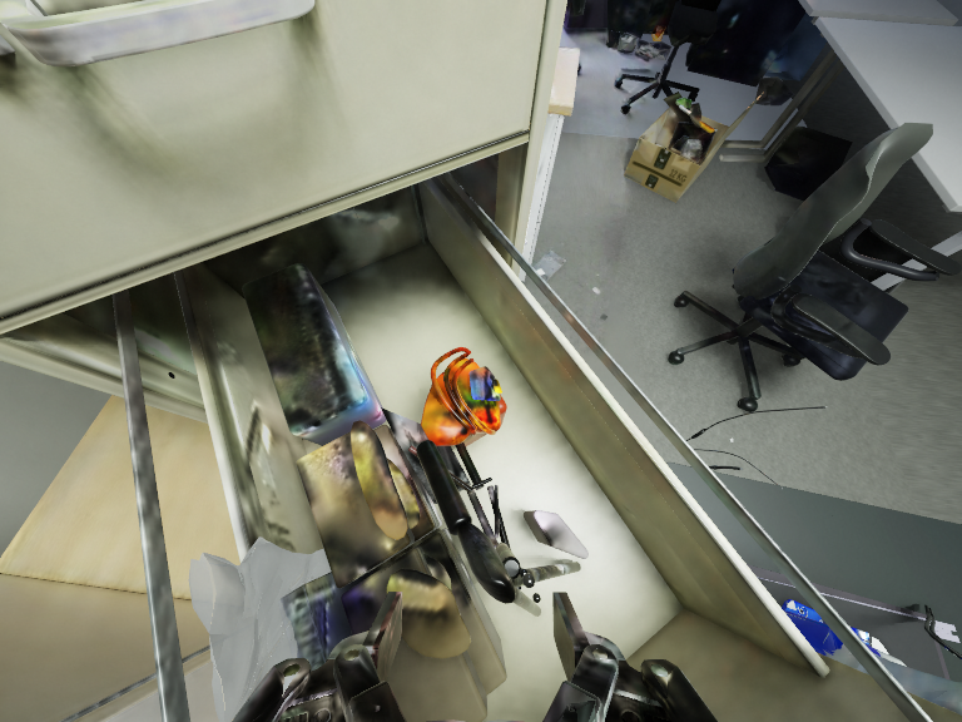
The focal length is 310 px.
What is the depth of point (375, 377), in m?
0.47
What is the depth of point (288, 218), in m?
0.20
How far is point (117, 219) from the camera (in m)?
0.16
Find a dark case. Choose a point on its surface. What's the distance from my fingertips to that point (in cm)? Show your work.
Where the fingertips would meet: at (478, 599), depth ≈ 16.7 cm
Dark case: at (276, 305), depth ≈ 39.0 cm
Forward = object depth − fingertip depth = 39.0 − 16.7 = 22.3 cm
Right of the fingertips ≈ -25.3 cm
Down from the fingertips ≈ -19.7 cm
Straight-line distance = √(forward² + right² + down²) = √(22.3² + (-25.3)² + (-19.7)²) = 39.1 cm
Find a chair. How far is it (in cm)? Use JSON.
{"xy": [837, 324], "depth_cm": 102.7}
